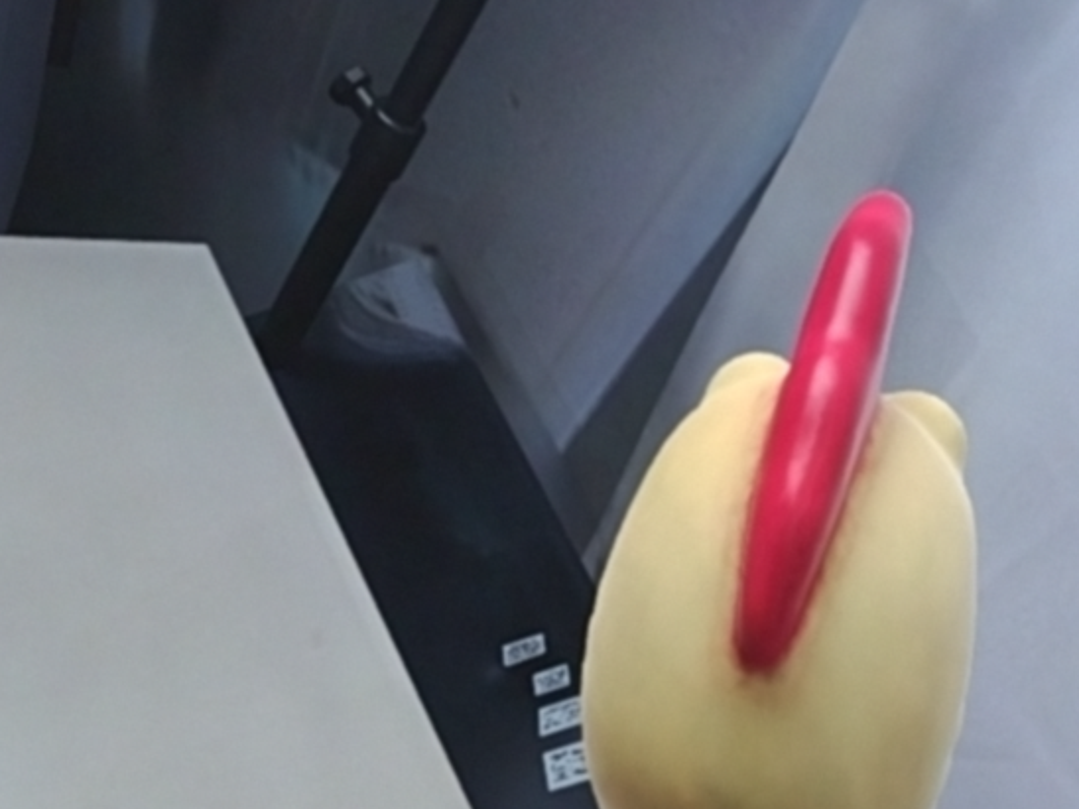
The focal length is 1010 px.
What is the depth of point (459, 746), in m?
0.59
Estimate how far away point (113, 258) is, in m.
0.51
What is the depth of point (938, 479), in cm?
9.0
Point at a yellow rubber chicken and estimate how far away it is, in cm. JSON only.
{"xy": [770, 613], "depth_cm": 7.4}
